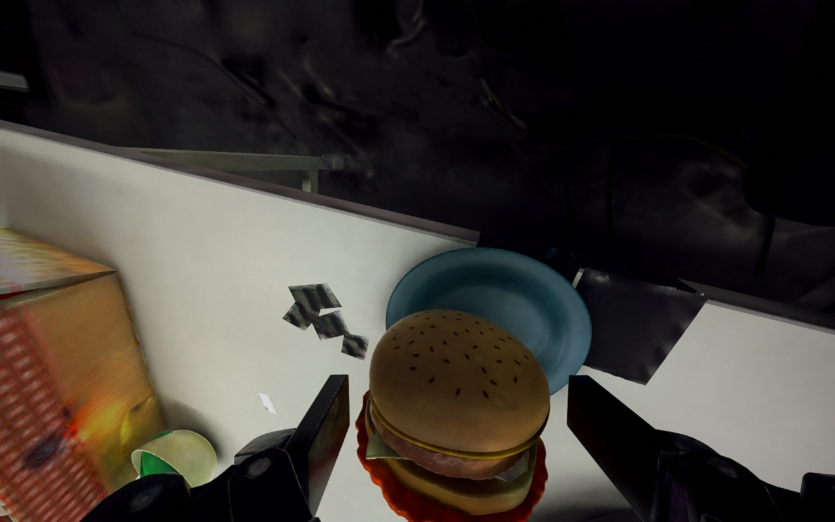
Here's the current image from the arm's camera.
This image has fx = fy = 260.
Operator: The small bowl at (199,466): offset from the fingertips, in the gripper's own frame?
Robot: 23.0 cm to the left, 16.2 cm down, 12.6 cm forward
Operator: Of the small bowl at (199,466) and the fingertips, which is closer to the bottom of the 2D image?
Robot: the small bowl at (199,466)
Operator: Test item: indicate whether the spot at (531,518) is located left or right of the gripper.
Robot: right
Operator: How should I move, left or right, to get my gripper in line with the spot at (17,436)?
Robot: left
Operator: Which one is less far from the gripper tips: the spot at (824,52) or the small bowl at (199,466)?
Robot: spot at (824,52)
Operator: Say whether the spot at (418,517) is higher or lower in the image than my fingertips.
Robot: lower
